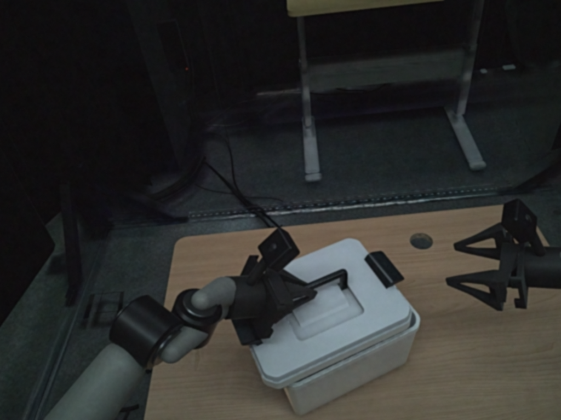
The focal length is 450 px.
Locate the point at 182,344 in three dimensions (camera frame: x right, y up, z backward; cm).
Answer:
(-10.8, -14.9, -49.7)

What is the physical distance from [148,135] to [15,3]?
713 mm

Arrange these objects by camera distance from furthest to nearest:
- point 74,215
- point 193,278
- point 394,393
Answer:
point 74,215 → point 193,278 → point 394,393

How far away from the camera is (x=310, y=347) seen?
632mm

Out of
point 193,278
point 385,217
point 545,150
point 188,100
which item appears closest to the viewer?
point 193,278

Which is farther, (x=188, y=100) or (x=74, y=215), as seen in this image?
(x=188, y=100)

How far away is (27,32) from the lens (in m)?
1.494

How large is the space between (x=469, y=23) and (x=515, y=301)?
1.715 m

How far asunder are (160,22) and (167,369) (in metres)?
1.630

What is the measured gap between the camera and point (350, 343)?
63.3 centimetres

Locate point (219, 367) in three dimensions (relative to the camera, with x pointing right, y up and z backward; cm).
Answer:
(-11.0, -28.5, -81.3)

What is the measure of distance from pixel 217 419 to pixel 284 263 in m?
0.351

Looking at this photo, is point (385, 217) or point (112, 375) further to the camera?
point (385, 217)

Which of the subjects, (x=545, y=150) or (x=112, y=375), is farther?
(x=545, y=150)

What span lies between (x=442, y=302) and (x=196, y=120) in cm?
192.6

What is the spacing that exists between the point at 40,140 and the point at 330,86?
126.6 cm

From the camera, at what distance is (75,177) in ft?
5.651

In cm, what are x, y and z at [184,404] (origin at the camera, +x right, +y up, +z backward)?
(-16.4, -33.3, -77.1)

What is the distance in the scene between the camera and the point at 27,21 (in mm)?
1460

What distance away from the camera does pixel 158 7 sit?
2029mm

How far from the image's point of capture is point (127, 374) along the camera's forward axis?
47.7 cm

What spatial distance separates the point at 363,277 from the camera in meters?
0.707

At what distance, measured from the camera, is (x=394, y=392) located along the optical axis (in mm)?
747
